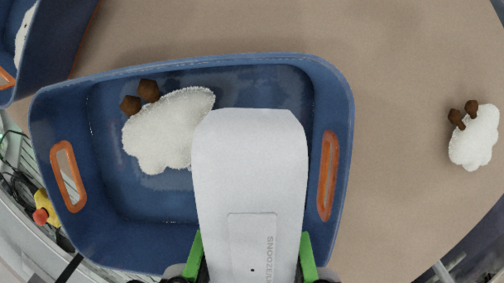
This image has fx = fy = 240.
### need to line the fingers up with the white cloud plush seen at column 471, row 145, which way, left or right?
Right.

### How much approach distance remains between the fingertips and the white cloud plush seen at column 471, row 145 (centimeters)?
Around 9.5 cm.

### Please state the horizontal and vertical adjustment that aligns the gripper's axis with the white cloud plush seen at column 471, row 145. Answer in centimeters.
Right 26.3 cm and up 3.8 cm.

